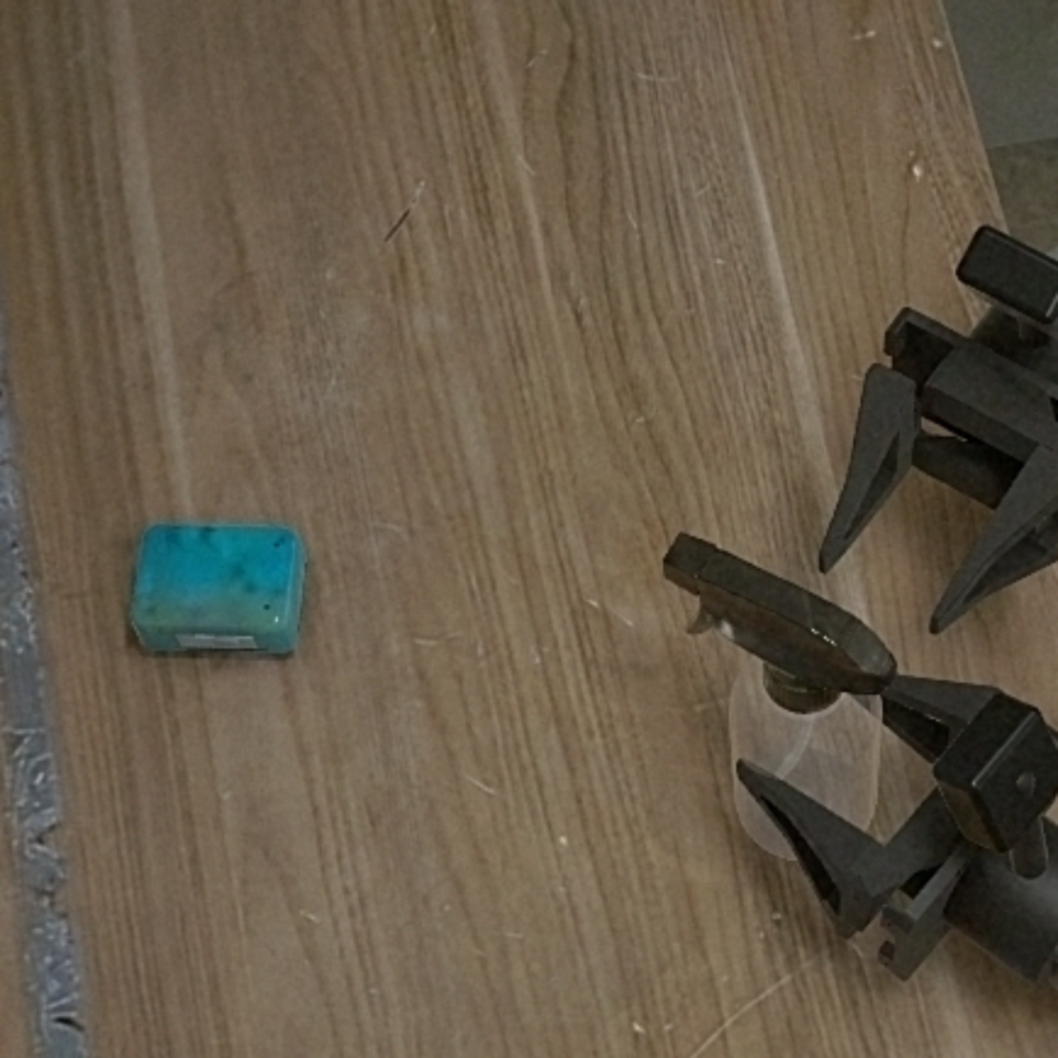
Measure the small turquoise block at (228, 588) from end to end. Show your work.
True size ≈ 7.0 cm
Edge pixels: (134, 586), (304, 590)
Apparent size = sqrt((304 - 134)^2 + (590 - 586)^2) = 170 px
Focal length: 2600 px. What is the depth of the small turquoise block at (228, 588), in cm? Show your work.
Depth = focal length * true size / apparent size = 2600 * 7.0 / 170 = 107.1 cm
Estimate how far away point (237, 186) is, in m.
1.224
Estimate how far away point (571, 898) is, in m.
1.085
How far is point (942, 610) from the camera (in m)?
0.993
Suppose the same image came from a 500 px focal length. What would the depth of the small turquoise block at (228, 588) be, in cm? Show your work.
Depth = focal length * true size / apparent size = 500 * 7.0 / 170 = 20.6 cm
